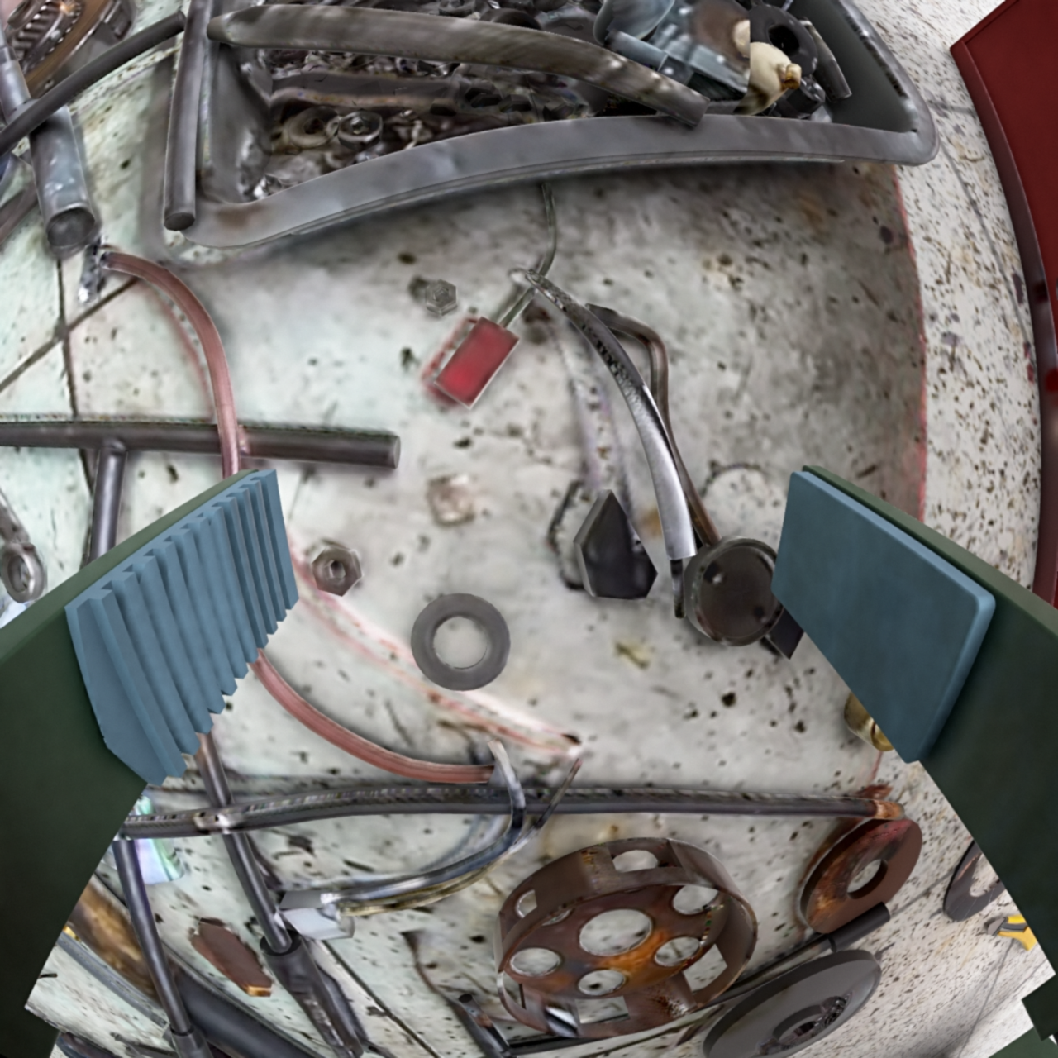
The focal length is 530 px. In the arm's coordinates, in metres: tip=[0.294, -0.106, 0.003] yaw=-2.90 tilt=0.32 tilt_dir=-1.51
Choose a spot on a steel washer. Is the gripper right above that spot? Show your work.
Steel washer: at (474, 681)
Where the gripper would land: (514, 516)
Gap right in the picture ≈ -0.013 m
Gap up in the picture ≈ -0.048 m
Picture right, in the arm's axes = (cos(yaw), sin(yaw)) = (cos(-2.90), sin(-2.90)) = (-0.971, -0.239)
Picture up, in the arm's axes = (-sin(yaw), cos(yaw)) = (0.239, -0.971)
Move = gap right * picture right + gap up * picture up = -0.013 * (-0.971, -0.239) + (-0.048) * (0.239, -0.971) = (0.001, 0.050) m
New position = tip + move = (0.294, -0.106) + (0.001, 0.050) = (0.295, -0.056) m
Length of the move = sqrt(0.001^2 + 0.050^2) = 0.050 m
Lined up (within 0.02 m)? 0.050 >= 0.02, so no
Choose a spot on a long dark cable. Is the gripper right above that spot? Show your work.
Long dark cable: at (226, 817)
Where the gripper would land: (514, 516)
Gap right in the picture ≈ -0.093 m
Gap up in the picture ≈ -0.090 m
Picture right, in the arm's axes = (cos(yaw), sin(yaw)) = (cos(-2.90), sin(-2.90)) = (-0.971, -0.239)
Picture up, in the arm's axes = (-sin(yaw), cos(yaw)) = (0.239, -0.971)
Move = gap right * picture right + gap up * picture up = -0.093 * (-0.971, -0.239) + (-0.090) * (0.239, -0.971) = (0.069, 0.110) m
New position = tip + move = (0.294, -0.106) + (0.069, 0.110) = (0.363, 0.004) m
Length of the move = sqrt(0.069^2 + 0.110^2) = 0.130 m
Lined up (within 0.02 m)? 0.130 >= 0.02, so no
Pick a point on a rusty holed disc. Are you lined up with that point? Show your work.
Rusty holed disc: at (581, 897)
Where the gripper would land: (514, 516)
Gap right in the picture ≈ 0.018 m
Gap up in the picture ≈ -0.117 m
Picture right, in the arm's axes = (cos(yaw), sin(yaw)) = (cos(-2.90), sin(-2.90)) = (-0.971, -0.239)
Picture up, in the arm's axes = (-sin(yaw), cos(yaw)) = (0.239, -0.971)
Move = gap right * picture right + gap up * picture up = 0.018 * (-0.971, -0.239) + (-0.117) * (0.239, -0.971) = (-0.045, 0.109) m
New position = tip + move = (0.294, -0.106) + (-0.045, 0.109) = (0.249, 0.003) m
Length of the move = sqrt((-0.045)^2 + 0.109^2) = 0.118 m
Lined up (within 0.02 m)? 0.118 >= 0.02, so no
